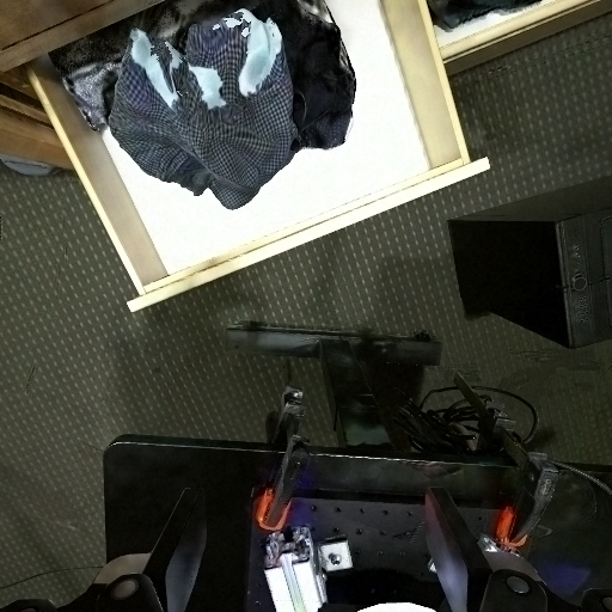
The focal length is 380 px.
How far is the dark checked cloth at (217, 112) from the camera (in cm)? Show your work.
True size ≈ 28.4 cm
Edge pixels: (111, 131), (292, 99)
Size in pixels = √((292 - 111)² + (131 - 99)²) = 184 px
Distance from the camera = focal length · true size / size in pixels = 380 · 28.4 / 184 = 58.7 cm
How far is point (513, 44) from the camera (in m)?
0.90
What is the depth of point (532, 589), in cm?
8.7
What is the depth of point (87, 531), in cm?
127.6
